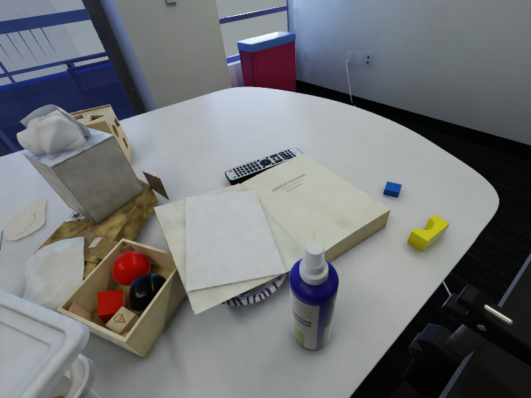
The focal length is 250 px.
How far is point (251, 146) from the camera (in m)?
0.742
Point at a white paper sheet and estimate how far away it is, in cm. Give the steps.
Position in the image: (227, 219)
Endpoints: (186, 244), (269, 228)
Span in the image = √((269 − 186)² + (244 − 228)²) = 85 px
Actual span ≈ 13.8 cm
Distance = focal length × actual span / span in the image = 250 × 13.8 / 85 = 40.6 cm
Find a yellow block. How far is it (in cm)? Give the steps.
Position in the image: (423, 239)
Endpoints: (412, 245), (443, 220)
Span in the image = √((443 − 412)² + (245 − 220)²) = 40 px
Actual span ≈ 6.9 cm
Distance = focal length × actual span / span in the image = 250 × 6.9 / 40 = 43.1 cm
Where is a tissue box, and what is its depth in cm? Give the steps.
Position in the image: (99, 165)
Endpoints: (49, 184), (108, 133)
Span in the image = √((108 − 49)² + (184 − 133)²) = 78 px
Actual span ≈ 14.8 cm
Distance = focal length × actual span / span in the image = 250 × 14.8 / 78 = 47.4 cm
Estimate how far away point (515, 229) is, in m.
1.330
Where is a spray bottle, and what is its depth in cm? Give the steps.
Position in the image: (305, 324)
Endpoints: (291, 304), (335, 304)
Span in the image = 335 − 291 = 44 px
Actual span ≈ 4.6 cm
Distance = focal length × actual span / span in the image = 250 × 4.6 / 44 = 26.1 cm
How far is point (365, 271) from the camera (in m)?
0.403
